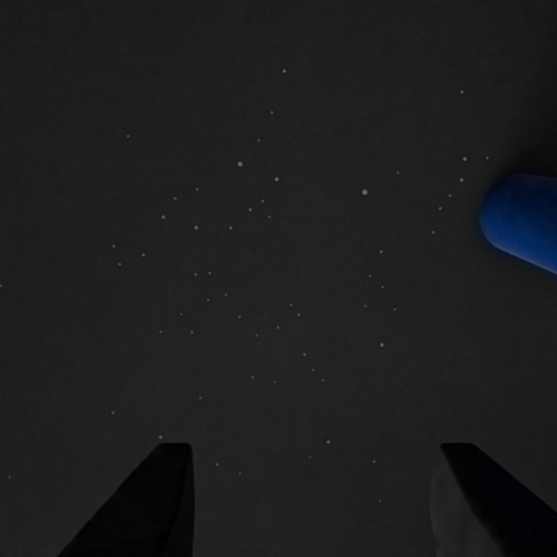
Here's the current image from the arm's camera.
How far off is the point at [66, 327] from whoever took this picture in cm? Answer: 17.1 centimeters.
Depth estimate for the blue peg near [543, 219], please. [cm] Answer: 13.3 centimeters.
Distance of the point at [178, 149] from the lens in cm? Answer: 16.6 centimeters.
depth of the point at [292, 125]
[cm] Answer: 16.6 centimeters.
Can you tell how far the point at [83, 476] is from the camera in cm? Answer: 17.7 centimeters.
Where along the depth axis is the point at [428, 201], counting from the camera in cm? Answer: 16.9 centimeters.
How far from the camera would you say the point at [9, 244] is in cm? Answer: 16.8 centimeters.
